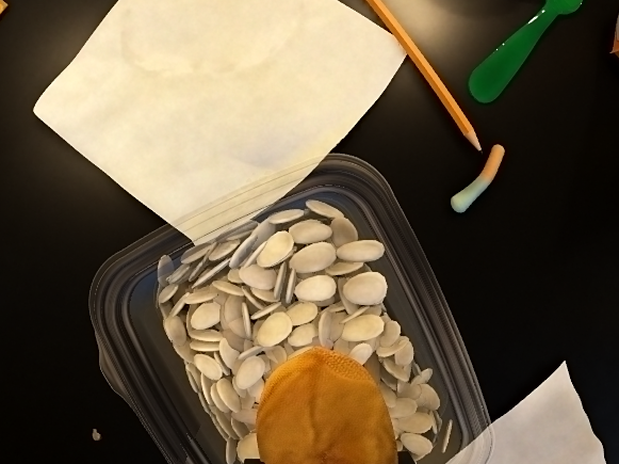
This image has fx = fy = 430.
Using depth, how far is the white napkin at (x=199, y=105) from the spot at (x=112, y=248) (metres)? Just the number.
0.097

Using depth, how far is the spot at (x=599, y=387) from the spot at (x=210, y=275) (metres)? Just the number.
0.302

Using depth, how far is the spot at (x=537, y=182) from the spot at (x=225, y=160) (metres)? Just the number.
0.200

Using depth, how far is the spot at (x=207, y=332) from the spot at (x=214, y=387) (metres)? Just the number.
0.028

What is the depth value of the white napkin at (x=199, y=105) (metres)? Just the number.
0.230

